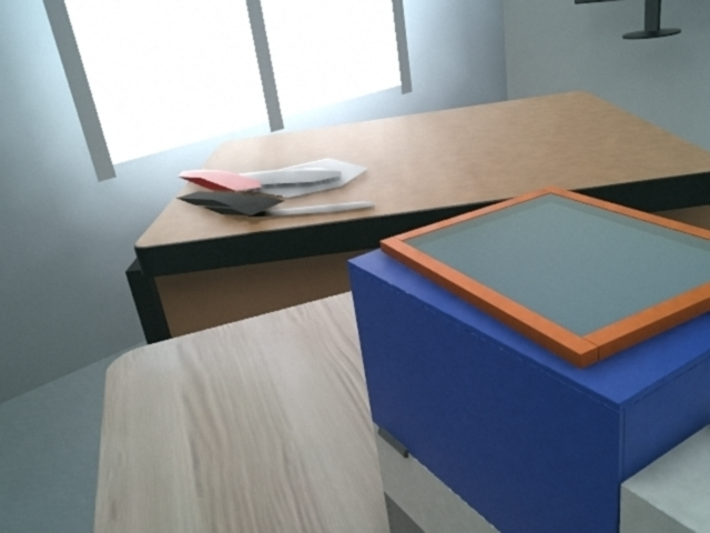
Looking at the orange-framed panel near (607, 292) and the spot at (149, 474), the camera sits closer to the orange-framed panel near (607, 292).
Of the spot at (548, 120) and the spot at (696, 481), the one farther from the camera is the spot at (548, 120).
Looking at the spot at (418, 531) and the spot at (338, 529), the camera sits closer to the spot at (418, 531).
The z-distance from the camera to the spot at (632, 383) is 0.207 m.
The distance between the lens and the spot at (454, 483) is 0.309 m.
